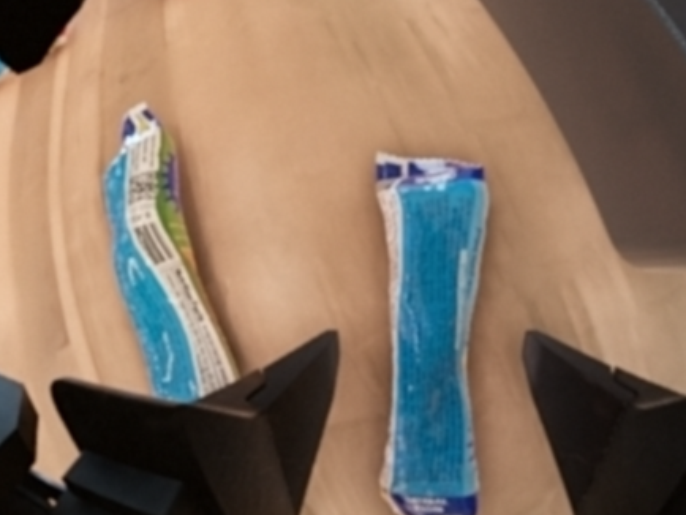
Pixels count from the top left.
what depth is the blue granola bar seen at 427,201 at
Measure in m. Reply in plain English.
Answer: It's 0.114 m away.
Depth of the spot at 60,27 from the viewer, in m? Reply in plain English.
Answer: That's 0.010 m.
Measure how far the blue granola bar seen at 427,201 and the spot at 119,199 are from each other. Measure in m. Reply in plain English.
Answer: Close to 0.113 m.
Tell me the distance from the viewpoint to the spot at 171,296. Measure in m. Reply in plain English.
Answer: Depth: 0.123 m.
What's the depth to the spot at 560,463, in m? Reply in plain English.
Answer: I'd estimate 0.071 m.
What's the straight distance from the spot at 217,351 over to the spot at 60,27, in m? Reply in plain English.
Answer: Around 0.125 m, point to point.
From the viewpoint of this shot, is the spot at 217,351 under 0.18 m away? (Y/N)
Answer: Y
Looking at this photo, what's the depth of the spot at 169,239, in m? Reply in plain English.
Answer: 0.125 m, roughly.
